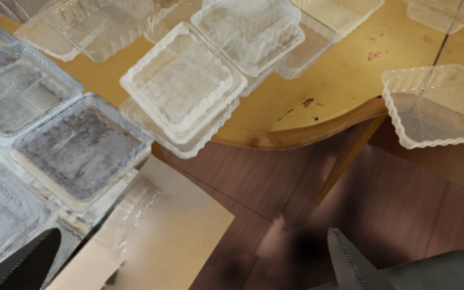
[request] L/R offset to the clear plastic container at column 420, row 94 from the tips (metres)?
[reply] right by 0.248 m
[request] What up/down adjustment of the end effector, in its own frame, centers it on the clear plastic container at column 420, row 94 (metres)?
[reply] down by 0.063 m
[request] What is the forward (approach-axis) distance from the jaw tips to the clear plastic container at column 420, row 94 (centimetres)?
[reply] 30.0 cm
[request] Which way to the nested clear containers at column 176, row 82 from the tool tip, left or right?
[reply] left
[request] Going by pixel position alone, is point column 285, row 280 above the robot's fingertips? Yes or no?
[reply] no
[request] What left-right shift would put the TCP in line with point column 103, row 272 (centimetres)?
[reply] left by 13.0 cm
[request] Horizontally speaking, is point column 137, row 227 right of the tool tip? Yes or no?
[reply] no
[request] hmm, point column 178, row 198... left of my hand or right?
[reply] left
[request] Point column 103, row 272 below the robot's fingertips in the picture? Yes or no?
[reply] yes
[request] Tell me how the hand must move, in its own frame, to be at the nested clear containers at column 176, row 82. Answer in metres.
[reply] left by 0.046 m, then down by 0.029 m, then forward by 0.244 m
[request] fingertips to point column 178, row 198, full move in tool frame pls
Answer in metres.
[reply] left by 0.053 m, then down by 0.174 m, then forward by 0.235 m
